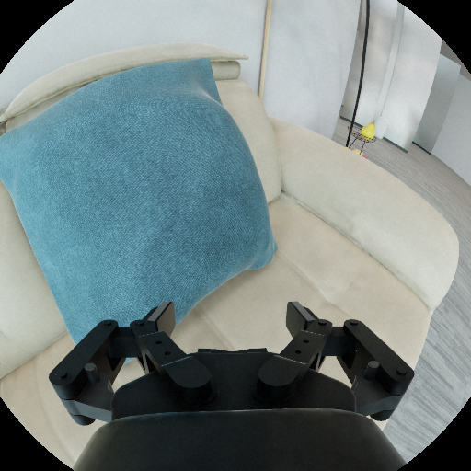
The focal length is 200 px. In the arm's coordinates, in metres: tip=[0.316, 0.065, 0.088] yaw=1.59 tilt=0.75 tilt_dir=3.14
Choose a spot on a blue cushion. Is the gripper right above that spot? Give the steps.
Blue cushion: at (141, 201)
Where the gripper would land: (227, 345)
Offset right in the picture ≈ -0.088 m
Offset up in the picture ≈ 0.092 m
Picture right, in the arm's axes = (cos(yaw), sin(yaw)) = (cos(1.59), sin(1.59)) = (-0.019, 1.000)
Picture up, in the arm's axes = (-sin(yaw), cos(yaw)) = (-1.000, -0.019)
Move = offset right × picture right + offset up × picture up = -0.088 × (-0.019, 1.000) + 0.092 × (-1.000, -0.019) = (-0.090, -0.090) m
Target = tip + move = (0.316, 0.065) + (-0.090, -0.090) = (0.226, -0.025) m
Length of the move = √((-0.090)² + (-0.090)²) = 0.127 m
Lined up (within 0.02 m)? 0.127 ≥ 0.02, so no
